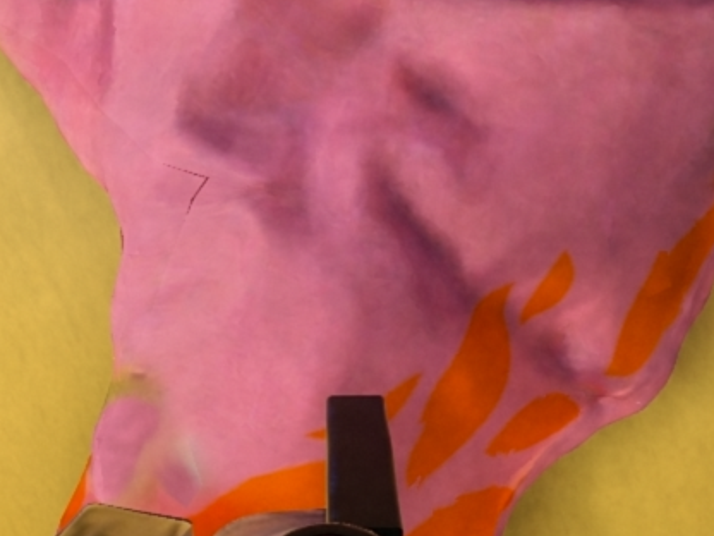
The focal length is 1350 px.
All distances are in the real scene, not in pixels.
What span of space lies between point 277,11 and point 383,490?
0.308 ft

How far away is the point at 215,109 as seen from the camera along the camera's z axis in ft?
0.69

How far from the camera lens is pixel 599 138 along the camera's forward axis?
0.21 m

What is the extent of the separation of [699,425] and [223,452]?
9.6 centimetres

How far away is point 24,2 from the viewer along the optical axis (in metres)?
0.23

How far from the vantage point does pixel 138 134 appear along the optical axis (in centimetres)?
20.8

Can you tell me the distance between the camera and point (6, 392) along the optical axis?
0.913ft

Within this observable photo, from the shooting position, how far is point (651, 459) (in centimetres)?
26.4

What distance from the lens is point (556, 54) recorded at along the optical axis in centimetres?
20.9

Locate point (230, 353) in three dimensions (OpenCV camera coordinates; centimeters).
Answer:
(-2.0, 1.3, 21.1)

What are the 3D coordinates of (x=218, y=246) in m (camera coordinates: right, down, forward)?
(-0.021, -0.003, 0.207)

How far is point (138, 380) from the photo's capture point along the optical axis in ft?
0.71

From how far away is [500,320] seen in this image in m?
0.23

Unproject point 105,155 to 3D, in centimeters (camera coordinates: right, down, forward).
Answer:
(-4.0, -1.8, 21.4)

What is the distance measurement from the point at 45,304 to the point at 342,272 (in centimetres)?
8.9

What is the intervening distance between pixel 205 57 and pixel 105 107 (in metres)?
0.02
